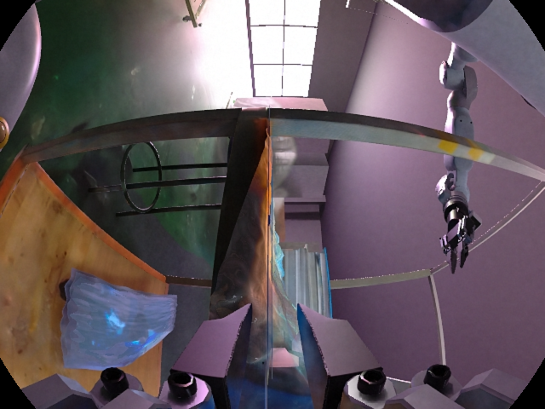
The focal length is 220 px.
Q1. depth from camera for the spot at (437, 301)
(Unit: cm) A rough figure will do. Digits only.
A1. 98

Q2. What's nearer the camera in this picture, the spot at (417, 275) or the spot at (285, 255)?
A2. spot at (285, 255)

Q3. Estimate depth: the spot at (461, 251). (Unit: cm) A rough figure will do. Digits only.
A3. 28

Q4. Am I right that the spot at (432, 279) is closer to the camera than the spot at (467, 160), or not? True or false?
A4. False

Q5. depth from camera for the spot at (466, 121)
(Unit: cm) A rough figure will do. Digits only.
A5. 38

Q6. how far between the spot at (461, 251) and the spot at (466, 121)
(Unit: cm) A rough figure will do. Digits only.
A6. 36

